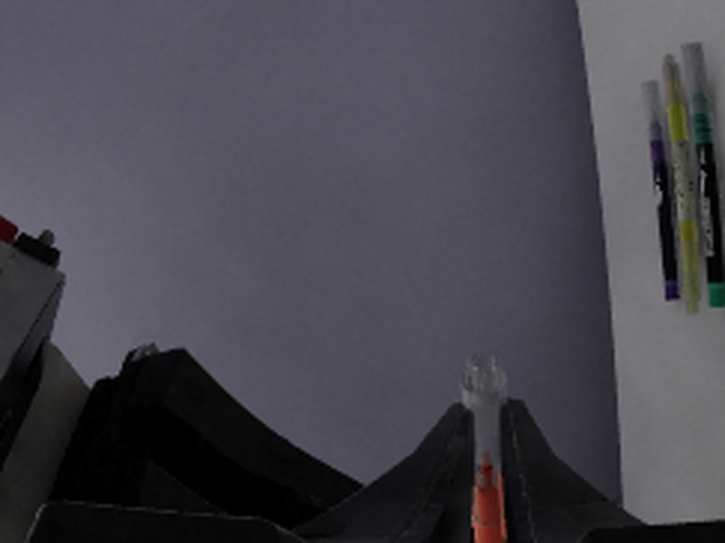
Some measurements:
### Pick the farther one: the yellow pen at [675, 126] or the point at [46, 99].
Of the yellow pen at [675, 126] and the point at [46, 99], the one with the larger depth is the point at [46, 99].

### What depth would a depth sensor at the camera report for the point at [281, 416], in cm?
Looking through the camera, the point at [281, 416] is about 63.9 cm away.

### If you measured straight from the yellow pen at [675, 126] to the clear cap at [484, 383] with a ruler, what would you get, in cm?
The 3D distance between the yellow pen at [675, 126] and the clear cap at [484, 383] comes to 26.5 cm.

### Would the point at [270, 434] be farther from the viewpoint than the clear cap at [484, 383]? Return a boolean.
True

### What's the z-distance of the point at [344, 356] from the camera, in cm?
In camera coordinates, the point at [344, 356] has a depth of 62.8 cm.

